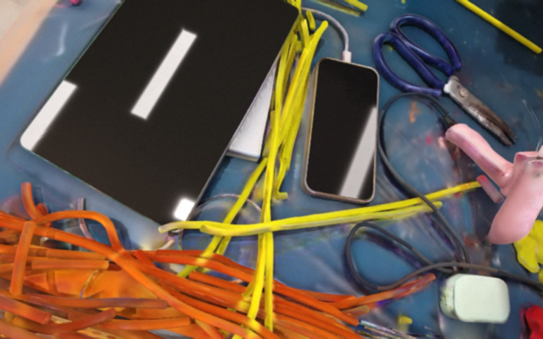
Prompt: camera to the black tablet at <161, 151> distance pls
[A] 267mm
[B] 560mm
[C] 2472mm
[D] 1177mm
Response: [A] 267mm

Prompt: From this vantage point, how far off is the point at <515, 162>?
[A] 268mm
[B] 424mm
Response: [A] 268mm

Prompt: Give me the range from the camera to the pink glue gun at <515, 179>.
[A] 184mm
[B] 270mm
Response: [B] 270mm

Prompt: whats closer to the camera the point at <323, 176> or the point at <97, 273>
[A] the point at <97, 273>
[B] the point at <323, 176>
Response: [A] the point at <97, 273>

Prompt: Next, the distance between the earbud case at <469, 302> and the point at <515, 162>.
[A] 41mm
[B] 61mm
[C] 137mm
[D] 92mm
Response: [C] 137mm

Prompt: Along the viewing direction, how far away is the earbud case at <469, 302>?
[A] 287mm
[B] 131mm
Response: [A] 287mm

